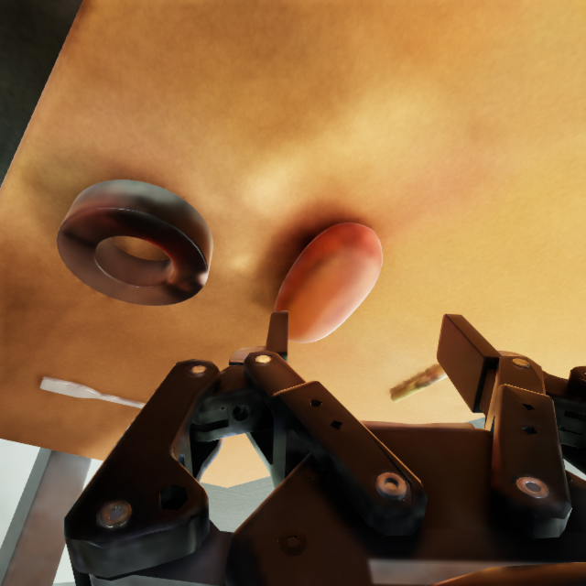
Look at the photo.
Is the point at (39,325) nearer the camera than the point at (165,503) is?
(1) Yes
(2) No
2
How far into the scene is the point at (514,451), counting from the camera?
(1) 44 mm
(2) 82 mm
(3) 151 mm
2
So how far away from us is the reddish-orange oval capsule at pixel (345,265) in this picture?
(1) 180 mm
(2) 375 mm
1
